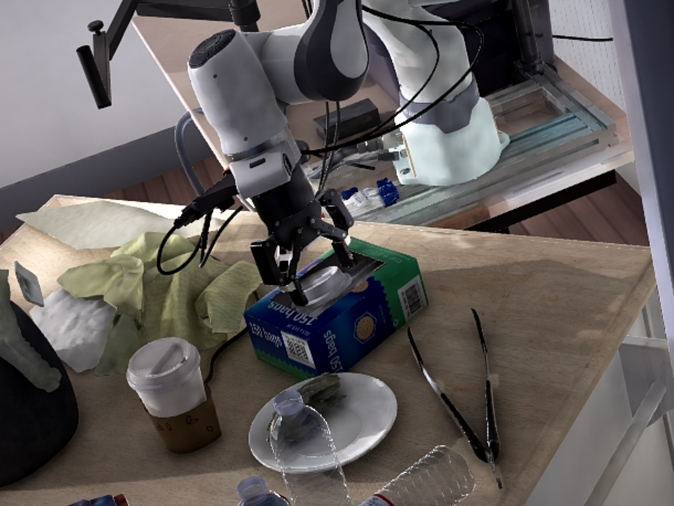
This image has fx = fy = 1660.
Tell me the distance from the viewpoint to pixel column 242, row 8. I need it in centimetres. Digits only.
258
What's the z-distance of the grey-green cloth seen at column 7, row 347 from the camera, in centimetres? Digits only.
200
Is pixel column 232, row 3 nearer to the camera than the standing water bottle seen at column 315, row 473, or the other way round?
standing water bottle seen at column 315, row 473
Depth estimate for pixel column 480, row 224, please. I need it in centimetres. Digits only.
257
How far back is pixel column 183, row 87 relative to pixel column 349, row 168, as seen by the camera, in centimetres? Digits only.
46
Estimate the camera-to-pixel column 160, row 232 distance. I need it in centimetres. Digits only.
244
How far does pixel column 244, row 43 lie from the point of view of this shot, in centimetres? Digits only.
199
